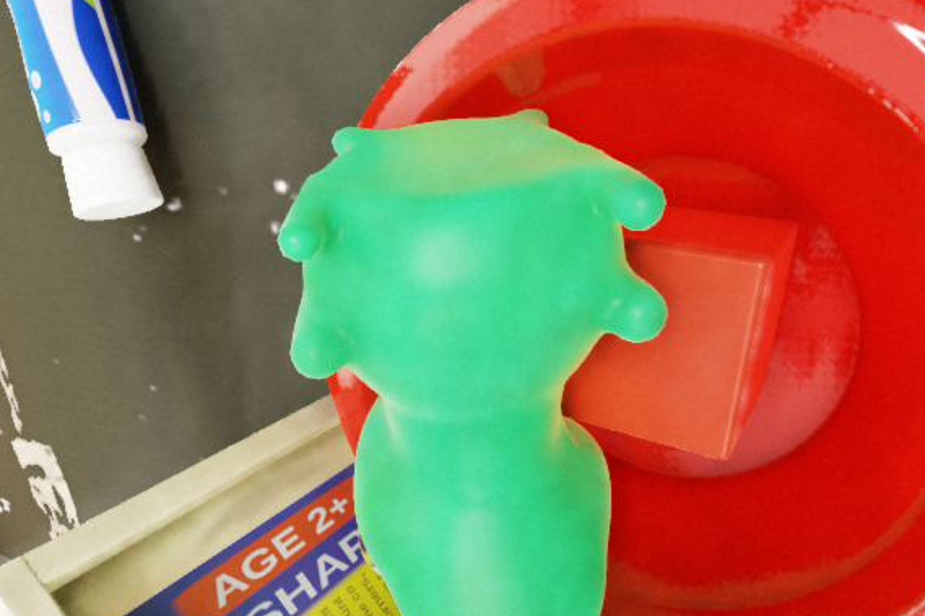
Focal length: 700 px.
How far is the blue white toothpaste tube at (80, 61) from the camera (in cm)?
24.0
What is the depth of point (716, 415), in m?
0.149
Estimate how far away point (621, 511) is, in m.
0.209
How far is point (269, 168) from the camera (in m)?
0.252
